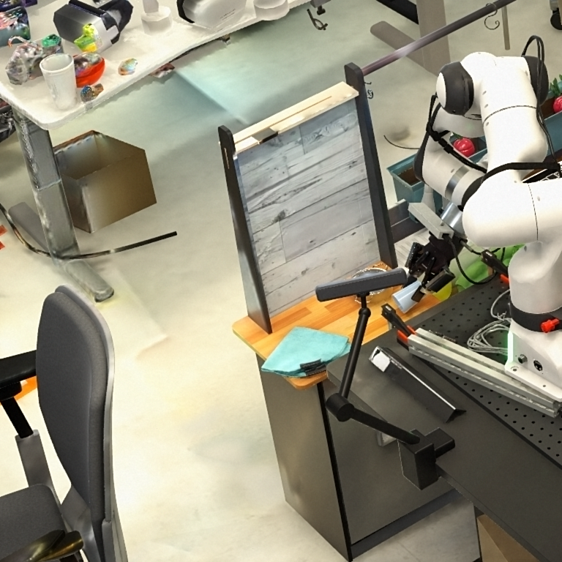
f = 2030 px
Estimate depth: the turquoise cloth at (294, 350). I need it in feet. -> About 14.4 ft.
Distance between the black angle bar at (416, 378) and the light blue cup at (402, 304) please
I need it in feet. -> About 1.4 ft.
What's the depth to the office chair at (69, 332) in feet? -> About 12.8 ft.
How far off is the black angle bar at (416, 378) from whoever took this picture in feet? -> About 13.1 ft.
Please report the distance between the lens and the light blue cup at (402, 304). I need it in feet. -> About 14.4 ft.
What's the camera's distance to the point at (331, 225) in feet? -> About 14.7 ft.
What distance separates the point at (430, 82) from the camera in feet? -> About 20.5 ft.
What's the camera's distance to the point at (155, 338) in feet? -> About 17.9 ft.
